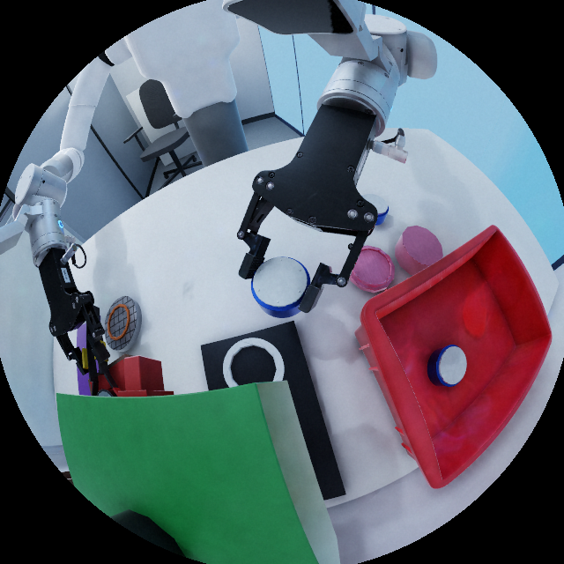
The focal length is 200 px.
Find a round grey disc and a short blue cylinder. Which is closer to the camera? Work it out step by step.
Round grey disc: pixel (129, 326), depth ≈ 21.7 cm
Short blue cylinder: pixel (268, 283), depth ≈ 14.3 cm
Compare the depths: 14.3 < 21.7
Closer: short blue cylinder
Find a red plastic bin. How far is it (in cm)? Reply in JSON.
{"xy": [455, 299], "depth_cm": 18.4}
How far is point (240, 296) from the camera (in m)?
0.229
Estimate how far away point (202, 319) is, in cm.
22.3
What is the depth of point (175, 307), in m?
0.234
